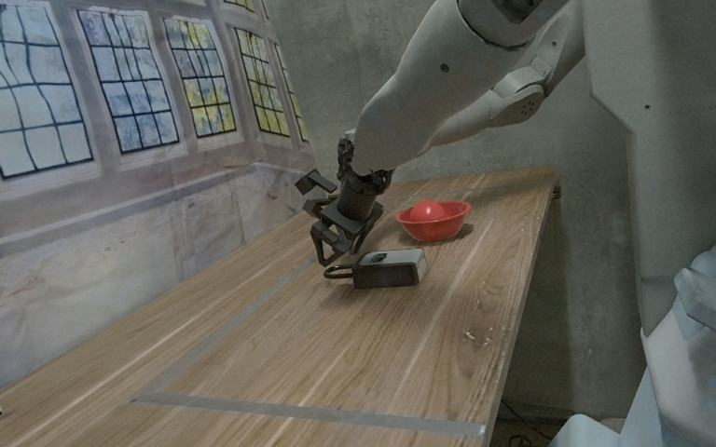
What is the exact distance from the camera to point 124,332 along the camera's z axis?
3.167ft

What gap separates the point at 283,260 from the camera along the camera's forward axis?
121.2 cm

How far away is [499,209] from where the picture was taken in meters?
1.276

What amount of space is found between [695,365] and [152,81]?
3.694 ft

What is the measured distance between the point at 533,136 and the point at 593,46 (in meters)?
0.761

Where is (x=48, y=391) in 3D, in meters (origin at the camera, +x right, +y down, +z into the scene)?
(-0.456, 0.248, 0.794)

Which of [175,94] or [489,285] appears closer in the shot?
[489,285]

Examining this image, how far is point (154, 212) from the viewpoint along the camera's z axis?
1.117 metres

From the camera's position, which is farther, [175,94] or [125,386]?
[175,94]

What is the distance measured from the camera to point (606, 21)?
87.3 centimetres

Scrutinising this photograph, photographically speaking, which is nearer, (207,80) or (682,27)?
(682,27)

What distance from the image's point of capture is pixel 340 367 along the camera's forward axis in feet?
2.297

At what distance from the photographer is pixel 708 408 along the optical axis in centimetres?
79.3

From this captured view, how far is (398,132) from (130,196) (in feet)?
2.106

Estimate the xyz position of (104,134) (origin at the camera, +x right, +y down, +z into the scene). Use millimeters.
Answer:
(-476, -167, 1011)

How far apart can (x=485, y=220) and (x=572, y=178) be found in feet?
1.849

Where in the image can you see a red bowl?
(443, 228)

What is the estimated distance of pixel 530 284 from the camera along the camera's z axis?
5.823ft
